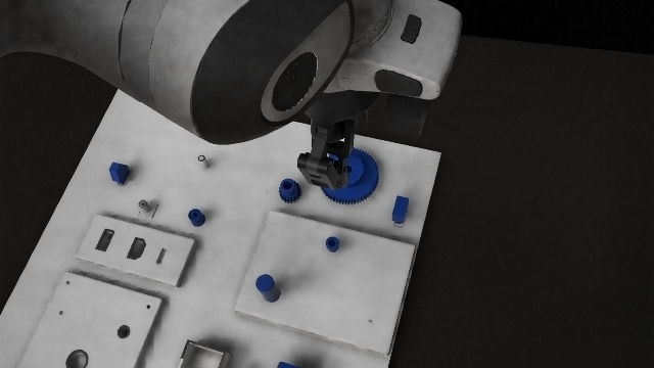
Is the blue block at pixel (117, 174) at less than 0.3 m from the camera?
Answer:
nope
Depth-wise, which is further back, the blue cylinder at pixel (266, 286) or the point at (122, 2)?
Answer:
the blue cylinder at pixel (266, 286)
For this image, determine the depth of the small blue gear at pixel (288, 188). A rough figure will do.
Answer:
about 0.61 m
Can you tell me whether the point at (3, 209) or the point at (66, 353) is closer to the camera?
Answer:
the point at (66, 353)
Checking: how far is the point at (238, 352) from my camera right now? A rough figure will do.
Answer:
about 0.55 m
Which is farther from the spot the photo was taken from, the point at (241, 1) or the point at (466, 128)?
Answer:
the point at (466, 128)
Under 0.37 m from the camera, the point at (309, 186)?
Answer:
nope
